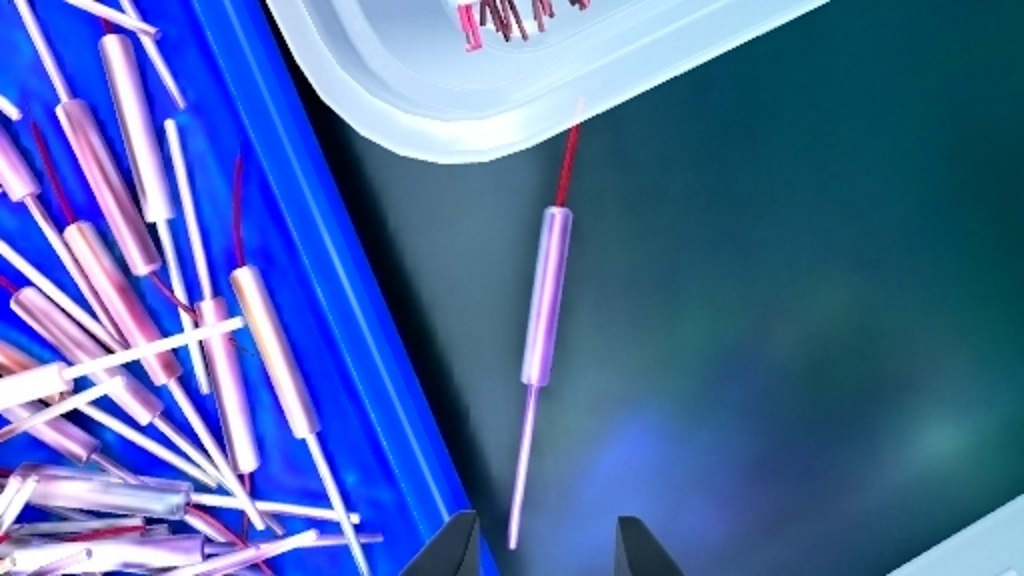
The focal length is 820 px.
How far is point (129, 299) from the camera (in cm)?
16.4
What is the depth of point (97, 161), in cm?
15.9
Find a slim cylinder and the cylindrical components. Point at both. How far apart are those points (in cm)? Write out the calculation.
Slim cylinder: at (547, 247), depth ~ 16.1 cm
Cylindrical components: at (457, 5), depth ~ 12.8 cm
Gap in the image plane ~ 3.9 cm
Depth gap = 16.1 - 12.8 = 3.3 cm
Straight-line distance = sqrt(gap in the image plane**2 + depth gap**2) = sqrt(3.9**2 + 3.3**2) = 5.1 cm
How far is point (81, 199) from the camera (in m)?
0.167
